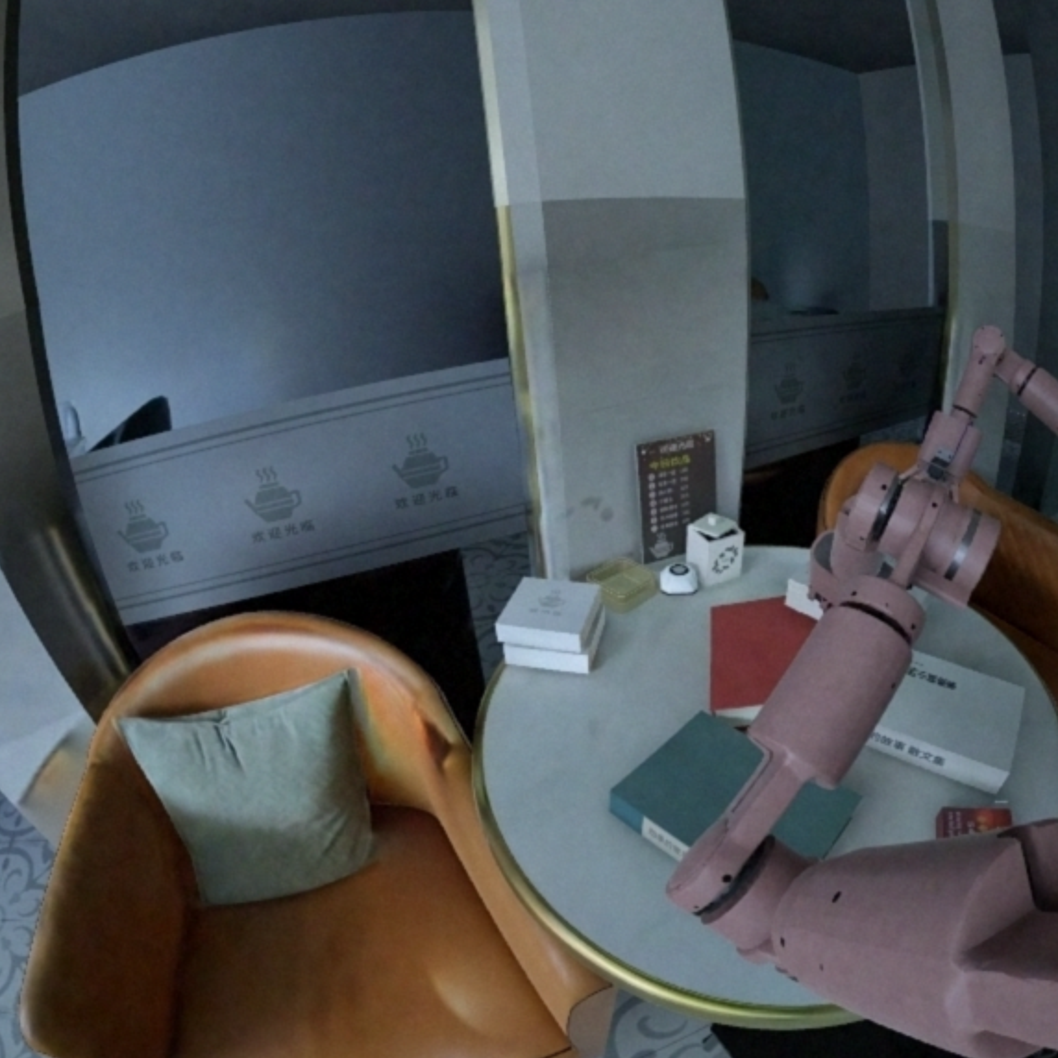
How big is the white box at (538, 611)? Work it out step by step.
Real size ~ 12.5 cm
Opposite edges: (505, 607), (593, 619)
Size in the image = sqrt((593 - 505)**2 + (619 - 607)**2) = 89 px
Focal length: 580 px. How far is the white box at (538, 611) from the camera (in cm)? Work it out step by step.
Distance = focal length * real size / size in the image = 580 * 12.5 / 89 = 81.5 cm
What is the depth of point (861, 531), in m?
0.34
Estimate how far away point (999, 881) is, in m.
0.09
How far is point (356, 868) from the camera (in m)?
0.76
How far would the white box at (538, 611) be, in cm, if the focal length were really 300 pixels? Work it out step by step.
Distance = focal length * real size / size in the image = 300 * 12.5 / 89 = 42.1 cm
